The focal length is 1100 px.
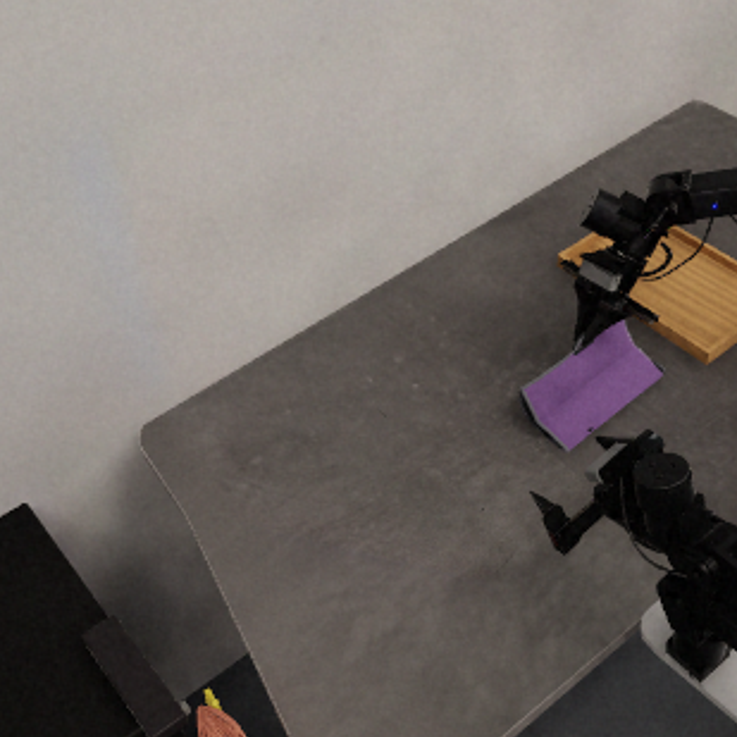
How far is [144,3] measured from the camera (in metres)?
1.31

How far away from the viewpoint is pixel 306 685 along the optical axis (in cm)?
137.8

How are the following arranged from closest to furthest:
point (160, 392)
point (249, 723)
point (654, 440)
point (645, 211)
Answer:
point (654, 440)
point (645, 211)
point (160, 392)
point (249, 723)

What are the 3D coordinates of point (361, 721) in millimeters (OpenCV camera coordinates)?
(-9, 425, 1340)

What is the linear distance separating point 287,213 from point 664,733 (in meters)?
1.21

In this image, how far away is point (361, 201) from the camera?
5.702 ft

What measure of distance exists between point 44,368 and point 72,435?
0.468 feet

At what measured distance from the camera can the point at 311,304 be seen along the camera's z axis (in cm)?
179.6

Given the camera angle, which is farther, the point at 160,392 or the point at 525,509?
the point at 160,392

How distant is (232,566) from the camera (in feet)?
4.95

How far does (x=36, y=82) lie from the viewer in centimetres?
127.5

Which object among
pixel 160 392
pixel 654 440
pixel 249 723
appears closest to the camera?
pixel 654 440

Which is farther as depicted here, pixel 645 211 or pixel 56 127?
pixel 645 211

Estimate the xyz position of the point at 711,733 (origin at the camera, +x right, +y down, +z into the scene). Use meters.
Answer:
(0.638, 0.677, 2.066)

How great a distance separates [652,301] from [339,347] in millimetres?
513

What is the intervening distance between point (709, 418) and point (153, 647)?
1084mm

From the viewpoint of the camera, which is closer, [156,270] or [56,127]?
[56,127]

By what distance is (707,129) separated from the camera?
211.4cm

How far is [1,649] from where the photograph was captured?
146.1 cm

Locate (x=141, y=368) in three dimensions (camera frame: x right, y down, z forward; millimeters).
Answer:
(-337, 0, 1635)

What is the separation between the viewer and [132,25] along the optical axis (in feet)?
4.30

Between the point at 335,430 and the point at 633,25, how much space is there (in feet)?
3.00

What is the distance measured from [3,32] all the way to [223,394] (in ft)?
2.25
